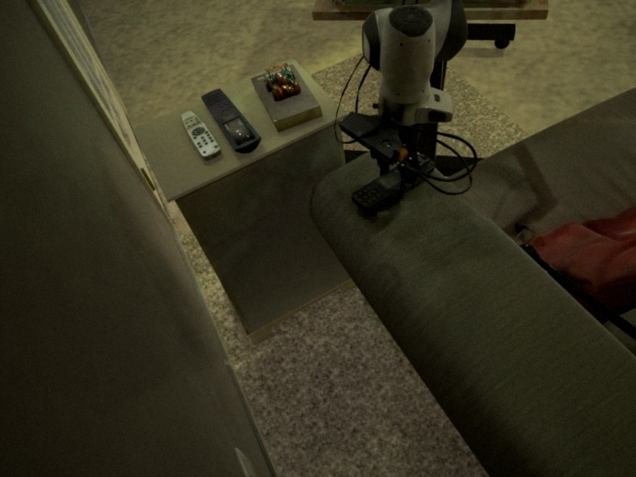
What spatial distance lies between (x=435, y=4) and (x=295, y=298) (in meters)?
0.936

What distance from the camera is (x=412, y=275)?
0.919m

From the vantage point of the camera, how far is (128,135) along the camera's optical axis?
1.979 m

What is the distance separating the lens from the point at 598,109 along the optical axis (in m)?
1.531

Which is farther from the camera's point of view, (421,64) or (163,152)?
(163,152)

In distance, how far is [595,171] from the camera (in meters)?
1.385

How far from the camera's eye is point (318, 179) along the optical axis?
121.6 centimetres

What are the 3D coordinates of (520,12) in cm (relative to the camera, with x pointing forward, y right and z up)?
(127.6, 50.7, 56.8)

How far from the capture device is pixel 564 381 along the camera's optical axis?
2.505 ft

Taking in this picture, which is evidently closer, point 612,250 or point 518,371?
point 518,371

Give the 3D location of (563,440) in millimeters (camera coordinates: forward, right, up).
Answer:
(718, 347, -285)

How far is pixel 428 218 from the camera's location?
0.989 m

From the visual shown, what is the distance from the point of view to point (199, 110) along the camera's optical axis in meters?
1.181

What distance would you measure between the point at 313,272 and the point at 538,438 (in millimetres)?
857

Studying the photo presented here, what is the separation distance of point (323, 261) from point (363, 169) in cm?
43.8

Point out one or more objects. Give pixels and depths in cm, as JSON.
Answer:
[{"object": "black rod", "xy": [583, 297], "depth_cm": 97.8}, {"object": "dark remote control", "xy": [384, 184], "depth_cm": 103.3}, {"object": "silver remote control", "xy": [194, 125], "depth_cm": 112.0}, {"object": "toy car", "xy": [278, 87], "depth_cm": 108.9}]

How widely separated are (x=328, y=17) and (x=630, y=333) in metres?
1.061

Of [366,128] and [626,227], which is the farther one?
[626,227]
